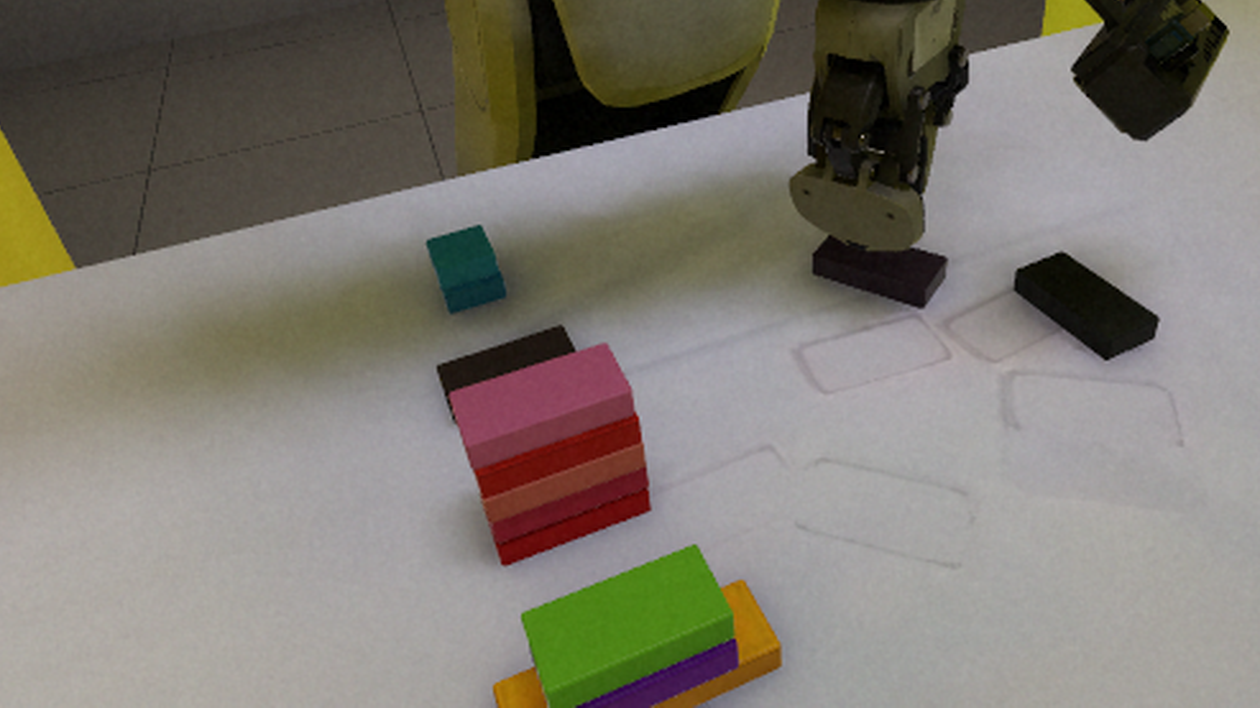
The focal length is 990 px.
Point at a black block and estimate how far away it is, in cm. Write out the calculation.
Position in the image: (1110, 333)
Opposite edges: (1027, 264), (1140, 344)
Apparent span = √((1140 - 1027)² + (344 - 264)²) = 138 px
Actual span ≈ 6.2 cm
Depth = focal length × actual span / apparent span = 990 × 6.2 / 138 = 44.5 cm
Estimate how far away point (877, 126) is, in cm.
40.8
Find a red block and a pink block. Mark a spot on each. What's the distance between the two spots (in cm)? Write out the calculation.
Red block: at (601, 438), depth ≈ 34.9 cm
Pink block: at (489, 423), depth ≈ 33.6 cm
Offset across the image ≈ 3.8 cm
Depth offset = 34.9 - 33.6 = 1.3 cm
Straight-line distance = √(offset across the image² + depth offset²) = √(3.8² + 1.3²) = 4.0 cm
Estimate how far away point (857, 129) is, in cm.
39.1
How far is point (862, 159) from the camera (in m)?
0.415
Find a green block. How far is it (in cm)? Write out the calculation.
Position in the image: (571, 632)
Opposite edges: (534, 665), (721, 590)
Apparent span = √((721 - 534)² + (665 - 590)²) = 201 px
Actual span ≈ 6.0 cm
Depth = focal length × actual span / apparent span = 990 × 6.0 / 201 = 29.6 cm
